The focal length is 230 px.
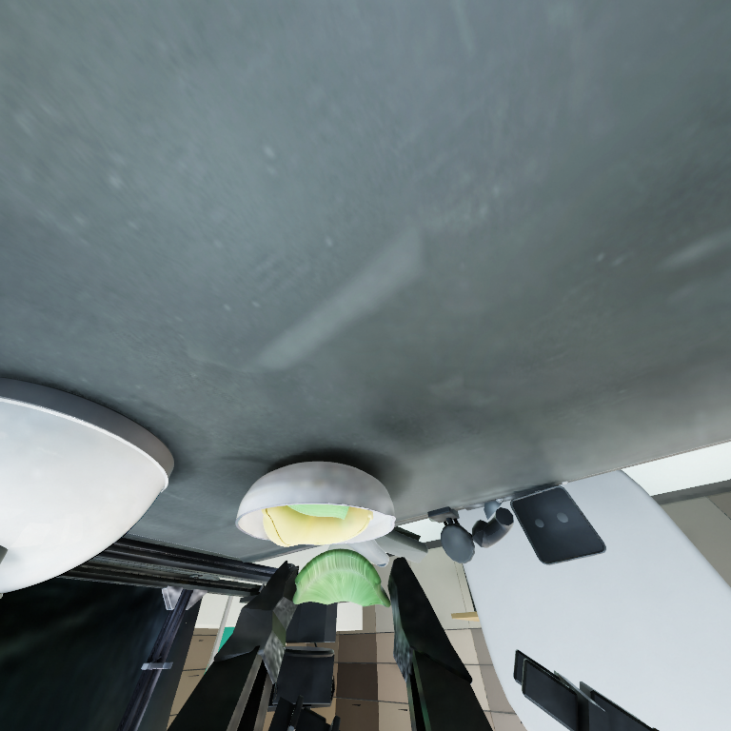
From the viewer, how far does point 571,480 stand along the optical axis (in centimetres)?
20.3

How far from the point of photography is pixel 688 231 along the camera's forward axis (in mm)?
79

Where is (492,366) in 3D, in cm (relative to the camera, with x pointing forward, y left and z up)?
(11.7, -6.4, -0.1)

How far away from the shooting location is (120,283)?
87mm

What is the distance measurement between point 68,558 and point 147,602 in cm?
47.6

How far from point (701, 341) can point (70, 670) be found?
2.434 ft

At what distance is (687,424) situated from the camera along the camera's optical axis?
15.1cm

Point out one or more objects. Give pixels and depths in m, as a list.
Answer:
- frying pan (334, 487): 0.142 m

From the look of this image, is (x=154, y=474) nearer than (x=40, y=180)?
No

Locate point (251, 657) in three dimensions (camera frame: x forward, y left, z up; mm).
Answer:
(64, 32, -81)

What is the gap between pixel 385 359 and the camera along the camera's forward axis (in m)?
0.113

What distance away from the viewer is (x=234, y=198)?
2.81 inches

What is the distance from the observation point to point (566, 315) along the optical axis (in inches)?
3.89

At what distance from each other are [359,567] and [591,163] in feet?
0.465

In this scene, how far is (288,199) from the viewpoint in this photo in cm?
7.2

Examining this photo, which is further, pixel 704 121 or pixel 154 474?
pixel 154 474

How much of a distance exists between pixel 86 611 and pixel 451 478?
590mm

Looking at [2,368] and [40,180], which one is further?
[2,368]
